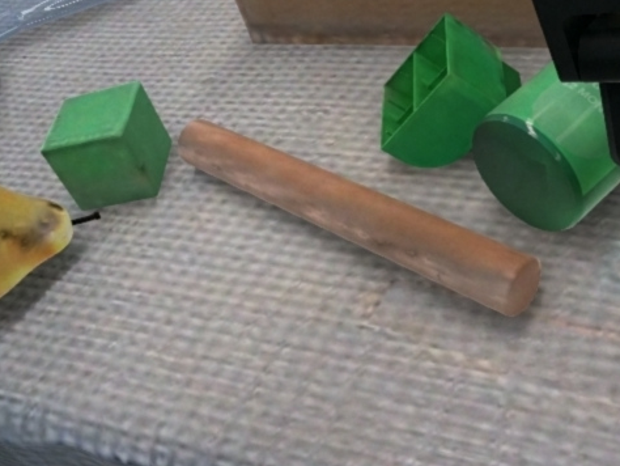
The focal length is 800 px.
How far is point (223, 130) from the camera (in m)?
0.481
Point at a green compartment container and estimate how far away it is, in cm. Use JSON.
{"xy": [449, 83], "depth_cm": 41.6}
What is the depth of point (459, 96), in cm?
42.2
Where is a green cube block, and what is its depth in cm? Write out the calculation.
Pixel: (118, 161)
Edge pixels: (48, 163), (167, 133)
Apparent size = sqrt((167 - 48)**2 + (163 - 133)**2) = 123 px
Actual size ~ 7.8 cm
Depth = focal length * actual size / apparent size = 800 * 7.8 / 123 = 50.7 cm
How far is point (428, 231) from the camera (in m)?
0.382
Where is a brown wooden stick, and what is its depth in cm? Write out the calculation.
Pixel: (385, 229)
Edge pixels: (346, 239), (369, 188)
Apparent size = sqrt((369 - 346)**2 + (239 - 188)**2) = 56 px
Actual size ~ 2.9 cm
Depth = focal length * actual size / apparent size = 800 * 2.9 / 56 = 41.4 cm
